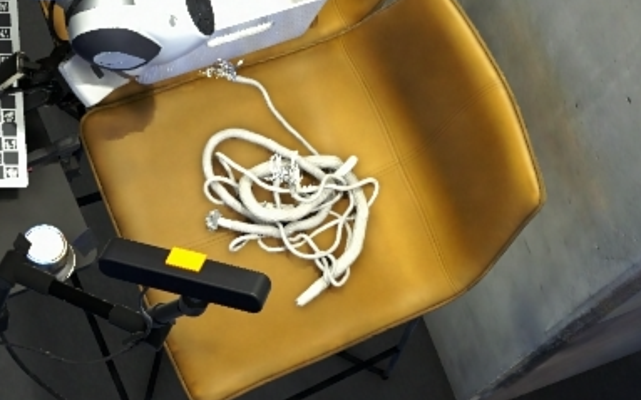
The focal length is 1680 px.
> In this image, is the point at column 136, row 220 over 1 m away from the camera?
Yes.
> Need depth of the braided white rope seen at column 263, row 226 from the camera.
About 2.35 m.
> What's the length of the vector from the braided white rope seen at column 263, row 226 to the tan chair seen at column 434, row 213?
About 0.24 m.
> What is the Euclidean distance between the point at column 233, row 7 and the point at column 199, row 200?
About 0.30 m.
> Would you say the tan chair seen at column 434, row 213 sits under 1 m away from the camera?
No.
> distance from camera to the point at column 215, row 66?
About 2.42 m.
